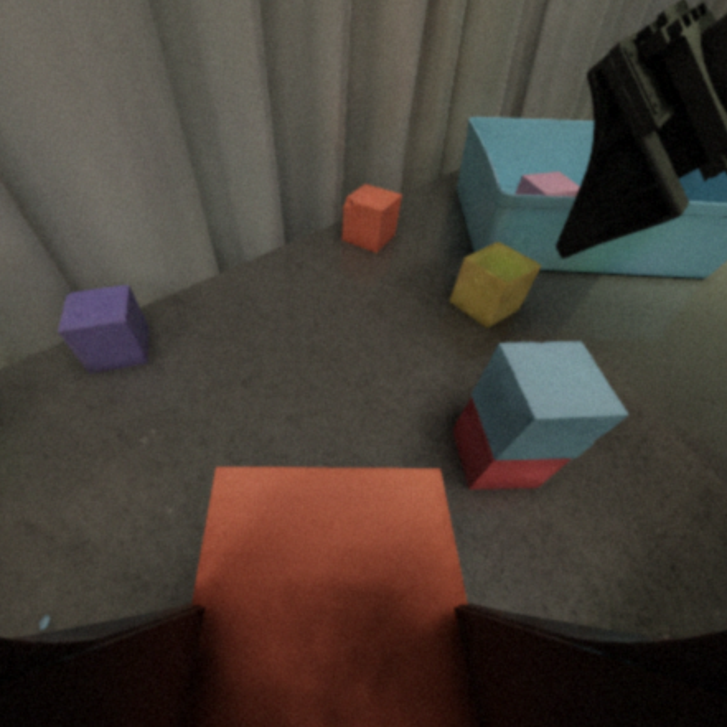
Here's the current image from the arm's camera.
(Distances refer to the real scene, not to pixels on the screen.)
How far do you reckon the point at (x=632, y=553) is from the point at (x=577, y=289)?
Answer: 0.338 m
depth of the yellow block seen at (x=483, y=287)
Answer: 0.450 m
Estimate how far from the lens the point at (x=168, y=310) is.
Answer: 0.441 m
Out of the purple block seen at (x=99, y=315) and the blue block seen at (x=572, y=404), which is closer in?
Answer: The blue block
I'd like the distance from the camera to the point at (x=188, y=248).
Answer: 0.449 m
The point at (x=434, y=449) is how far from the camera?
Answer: 0.352 m
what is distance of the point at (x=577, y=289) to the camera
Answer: 0.538 m
